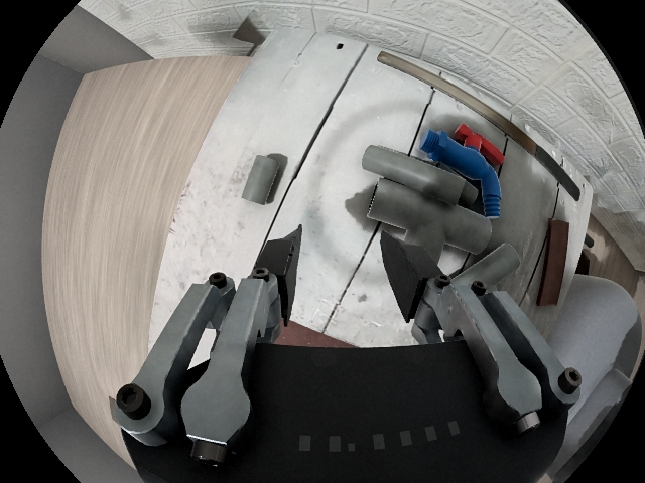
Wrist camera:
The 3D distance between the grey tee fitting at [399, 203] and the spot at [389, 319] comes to 102 mm.
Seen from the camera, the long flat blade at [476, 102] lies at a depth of 167 mm.
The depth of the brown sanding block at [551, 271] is 161 mm.
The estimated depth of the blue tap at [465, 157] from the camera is 154 mm.
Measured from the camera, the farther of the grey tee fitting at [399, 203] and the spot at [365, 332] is the spot at [365, 332].
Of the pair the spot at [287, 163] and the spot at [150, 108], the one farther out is the spot at [150, 108].
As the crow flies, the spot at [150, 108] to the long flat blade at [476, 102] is 792 mm.
